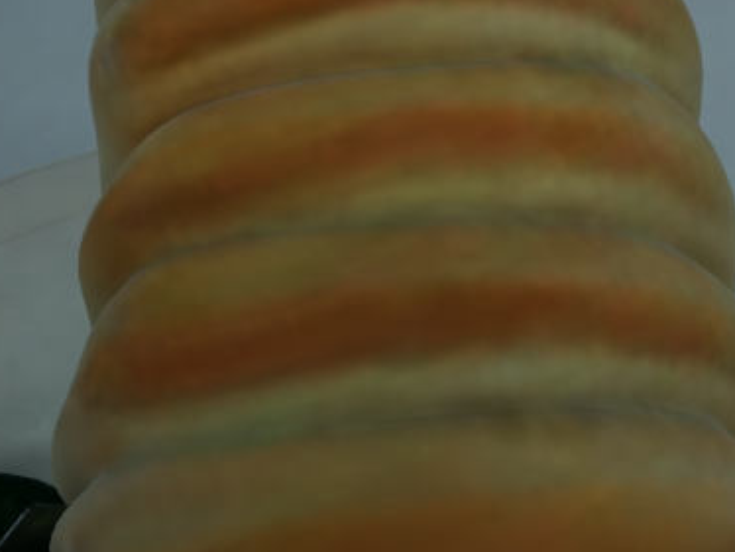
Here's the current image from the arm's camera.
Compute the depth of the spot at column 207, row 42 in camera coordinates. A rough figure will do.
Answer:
12 centimetres
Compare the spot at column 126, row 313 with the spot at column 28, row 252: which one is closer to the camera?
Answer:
the spot at column 126, row 313
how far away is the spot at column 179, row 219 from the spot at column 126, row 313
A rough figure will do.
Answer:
1 centimetre
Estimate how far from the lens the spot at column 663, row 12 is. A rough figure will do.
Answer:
13 centimetres
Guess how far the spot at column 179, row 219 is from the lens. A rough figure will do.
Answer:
11 centimetres
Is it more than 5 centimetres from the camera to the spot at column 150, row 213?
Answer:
yes
